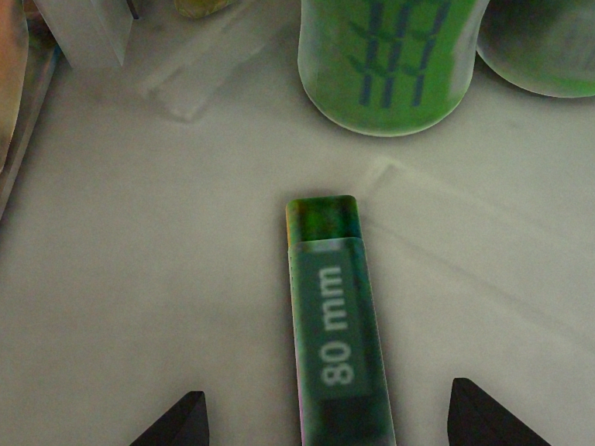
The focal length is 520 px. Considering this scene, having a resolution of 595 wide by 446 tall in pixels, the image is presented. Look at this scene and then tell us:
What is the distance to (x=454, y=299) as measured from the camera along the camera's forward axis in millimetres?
143

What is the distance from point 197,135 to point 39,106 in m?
0.06

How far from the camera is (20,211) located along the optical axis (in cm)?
16.5

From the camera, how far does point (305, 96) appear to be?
0.601ft

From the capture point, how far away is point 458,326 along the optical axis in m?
0.14

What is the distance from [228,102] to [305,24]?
0.04 m

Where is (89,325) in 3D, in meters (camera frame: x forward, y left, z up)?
(0.145, 0.056, -0.028)

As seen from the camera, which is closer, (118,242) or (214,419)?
(214,419)

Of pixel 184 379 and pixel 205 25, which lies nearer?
pixel 184 379

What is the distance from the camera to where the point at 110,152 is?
0.17 meters

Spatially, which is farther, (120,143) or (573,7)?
(120,143)

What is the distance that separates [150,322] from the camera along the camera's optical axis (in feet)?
0.47

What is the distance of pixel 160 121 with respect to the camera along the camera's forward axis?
18.1 centimetres

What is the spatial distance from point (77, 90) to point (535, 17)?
154 mm

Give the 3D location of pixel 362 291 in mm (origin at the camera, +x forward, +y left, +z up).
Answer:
(134, -17, -18)

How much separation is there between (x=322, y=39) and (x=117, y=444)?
120mm

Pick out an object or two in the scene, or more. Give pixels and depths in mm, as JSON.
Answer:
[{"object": "small dark green block", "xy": [318, 232], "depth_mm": 143}]

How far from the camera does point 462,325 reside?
13.9 centimetres
